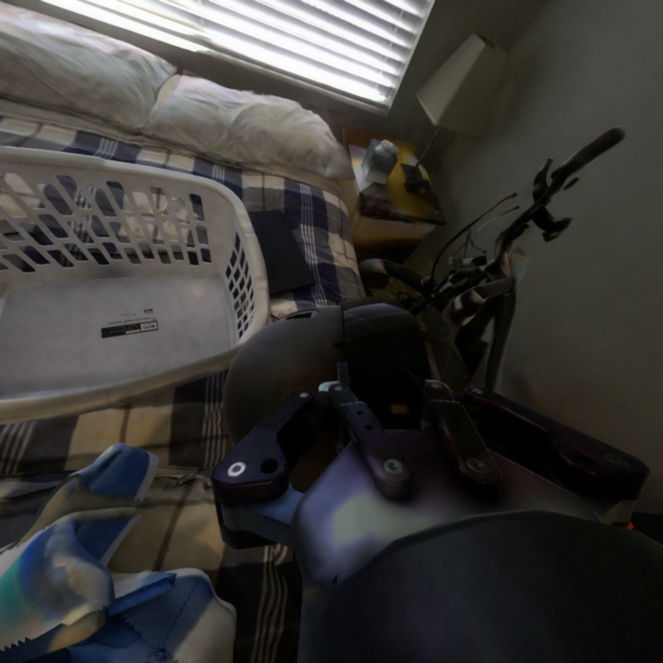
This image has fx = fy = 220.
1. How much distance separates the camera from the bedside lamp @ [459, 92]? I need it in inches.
33.1 inches
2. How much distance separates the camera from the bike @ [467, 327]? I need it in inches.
32.3 inches
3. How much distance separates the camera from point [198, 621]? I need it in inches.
9.4 inches
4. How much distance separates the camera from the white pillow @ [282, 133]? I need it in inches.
35.7 inches
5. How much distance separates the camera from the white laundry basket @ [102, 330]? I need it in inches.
20.8 inches
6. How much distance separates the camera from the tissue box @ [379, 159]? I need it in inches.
38.8 inches
